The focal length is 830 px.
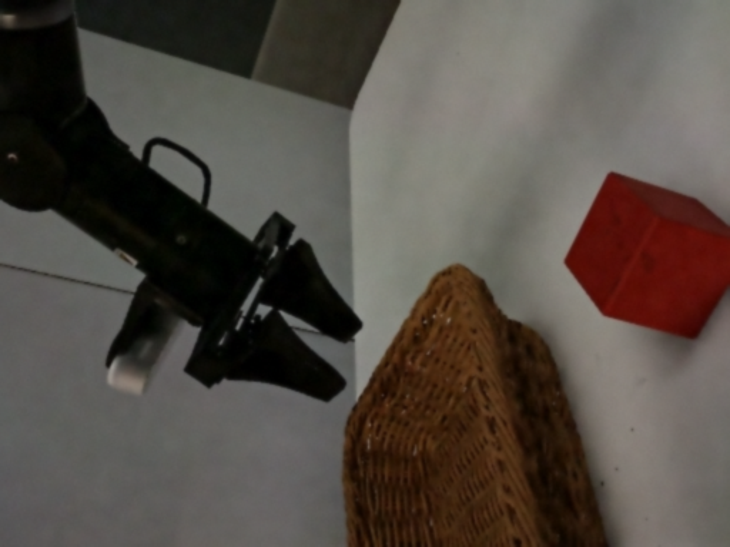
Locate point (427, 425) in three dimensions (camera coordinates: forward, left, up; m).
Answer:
(0.568, -0.043, -0.105)

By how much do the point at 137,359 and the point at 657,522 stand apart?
328 mm

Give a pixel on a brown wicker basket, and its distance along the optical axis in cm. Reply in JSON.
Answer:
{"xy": [522, 489], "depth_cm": 36.1}

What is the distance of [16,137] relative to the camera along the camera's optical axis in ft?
1.524

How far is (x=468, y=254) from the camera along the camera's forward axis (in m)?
0.629

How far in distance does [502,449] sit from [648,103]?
206 mm

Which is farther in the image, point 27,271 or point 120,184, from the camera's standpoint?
point 27,271

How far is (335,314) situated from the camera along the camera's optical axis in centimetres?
57.3

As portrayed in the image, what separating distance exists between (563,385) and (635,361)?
2.47 inches

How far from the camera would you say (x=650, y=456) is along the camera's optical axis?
14.94 inches

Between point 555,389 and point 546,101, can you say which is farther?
point 546,101

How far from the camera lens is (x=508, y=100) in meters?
0.624

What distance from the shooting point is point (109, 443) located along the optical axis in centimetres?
68.6

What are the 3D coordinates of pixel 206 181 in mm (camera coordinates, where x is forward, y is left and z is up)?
(561, 108, 62)

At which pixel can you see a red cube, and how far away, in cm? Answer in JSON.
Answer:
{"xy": [673, 267], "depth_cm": 34.7}

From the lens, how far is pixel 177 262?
0.501m

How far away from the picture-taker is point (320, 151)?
104.8cm

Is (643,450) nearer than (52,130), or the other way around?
(643,450)

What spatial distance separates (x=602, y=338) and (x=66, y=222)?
57.7cm
